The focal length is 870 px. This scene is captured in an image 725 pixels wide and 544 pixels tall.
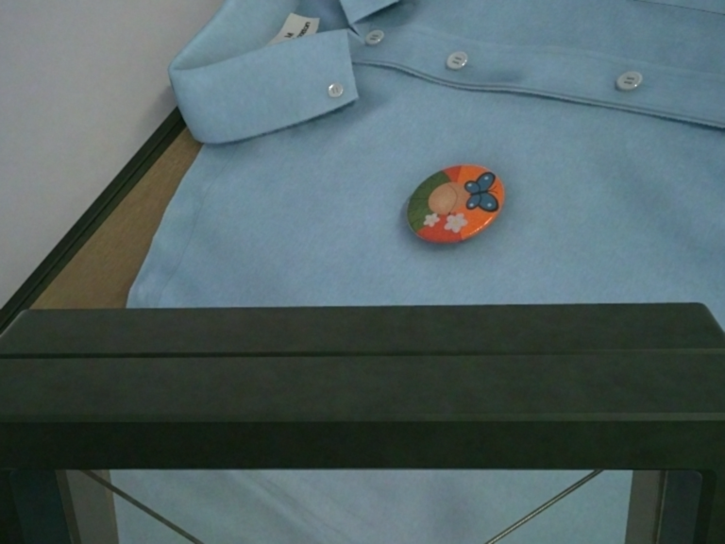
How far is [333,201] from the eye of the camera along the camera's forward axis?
0.41 m

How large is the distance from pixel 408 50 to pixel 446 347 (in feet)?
1.28

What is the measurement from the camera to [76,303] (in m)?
0.45

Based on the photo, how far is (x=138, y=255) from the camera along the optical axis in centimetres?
45.3

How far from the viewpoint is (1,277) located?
1.614ft

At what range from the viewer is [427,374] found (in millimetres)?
75

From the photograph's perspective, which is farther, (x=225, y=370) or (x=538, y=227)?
(x=538, y=227)

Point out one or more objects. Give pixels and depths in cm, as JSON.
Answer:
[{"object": "orange brooch", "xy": [448, 194], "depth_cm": 37.7}]

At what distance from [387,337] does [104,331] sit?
0.090ft

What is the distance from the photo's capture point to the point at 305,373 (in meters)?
0.08

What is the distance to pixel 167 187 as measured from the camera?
475 millimetres

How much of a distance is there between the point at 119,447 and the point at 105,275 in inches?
15.74

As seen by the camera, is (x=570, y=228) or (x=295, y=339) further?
(x=570, y=228)

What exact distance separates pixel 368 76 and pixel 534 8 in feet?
0.30

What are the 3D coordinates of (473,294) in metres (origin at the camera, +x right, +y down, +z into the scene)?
(0.045, 0.009, 0.356)

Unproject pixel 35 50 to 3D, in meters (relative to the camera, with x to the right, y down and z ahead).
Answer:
(-0.174, -0.117, 0.462)

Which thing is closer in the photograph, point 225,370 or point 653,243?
point 225,370

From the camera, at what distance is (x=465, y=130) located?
0.41 metres
